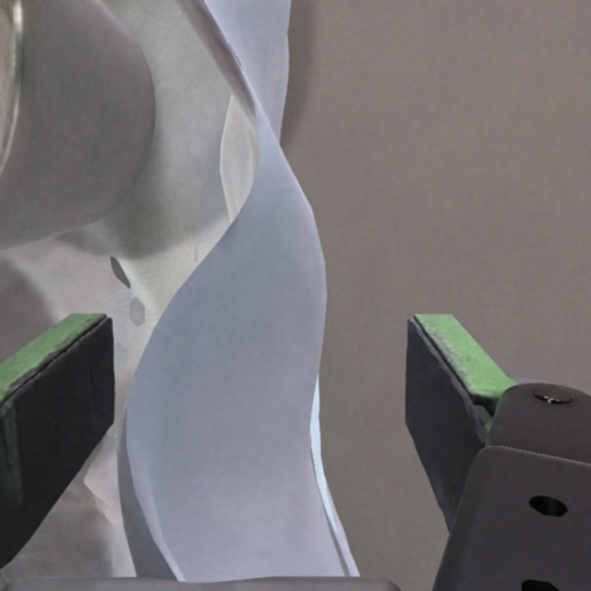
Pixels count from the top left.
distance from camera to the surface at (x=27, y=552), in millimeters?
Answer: 508 mm.
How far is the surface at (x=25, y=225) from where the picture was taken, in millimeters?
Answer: 356 mm.
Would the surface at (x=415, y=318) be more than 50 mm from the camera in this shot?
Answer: Yes.
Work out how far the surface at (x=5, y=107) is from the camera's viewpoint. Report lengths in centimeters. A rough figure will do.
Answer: 27 cm.
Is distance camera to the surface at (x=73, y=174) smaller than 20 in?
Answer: Yes.
